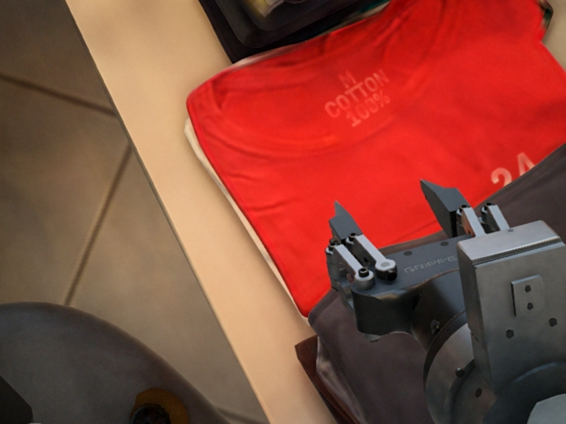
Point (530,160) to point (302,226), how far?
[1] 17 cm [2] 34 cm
[1] 17 cm
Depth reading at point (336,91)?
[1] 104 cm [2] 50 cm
[1] 104 cm
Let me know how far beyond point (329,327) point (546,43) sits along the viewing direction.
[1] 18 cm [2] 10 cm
[1] 18 cm
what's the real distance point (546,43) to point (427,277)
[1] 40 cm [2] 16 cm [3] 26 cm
[1] 40 cm
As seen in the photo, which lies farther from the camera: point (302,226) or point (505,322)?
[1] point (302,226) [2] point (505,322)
[1] point (302,226)
